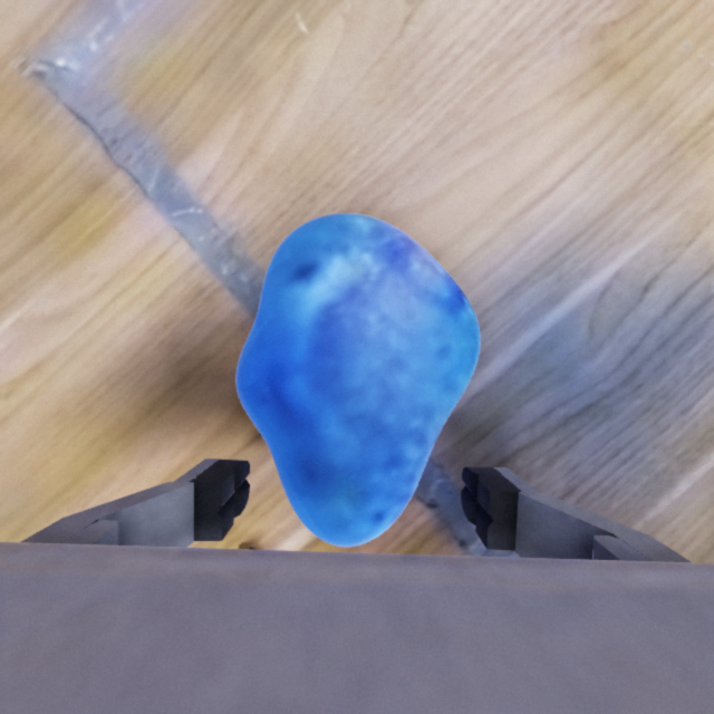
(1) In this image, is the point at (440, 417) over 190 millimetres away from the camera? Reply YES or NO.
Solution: NO
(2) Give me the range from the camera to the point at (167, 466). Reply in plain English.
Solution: Depth: 115 millimetres.
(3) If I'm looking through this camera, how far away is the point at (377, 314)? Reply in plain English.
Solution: It's about 79 millimetres away.
